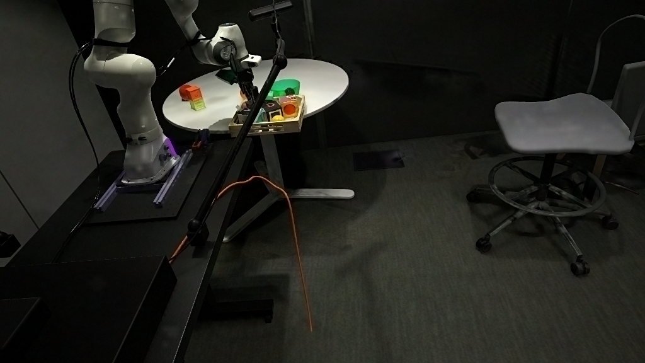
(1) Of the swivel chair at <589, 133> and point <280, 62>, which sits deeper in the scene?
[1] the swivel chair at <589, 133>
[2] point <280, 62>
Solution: 1
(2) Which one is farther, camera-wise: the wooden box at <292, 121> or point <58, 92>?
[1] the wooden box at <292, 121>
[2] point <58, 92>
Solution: 2
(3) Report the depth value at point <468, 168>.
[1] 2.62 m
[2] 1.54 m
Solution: 1
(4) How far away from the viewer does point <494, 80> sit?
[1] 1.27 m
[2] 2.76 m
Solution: 2
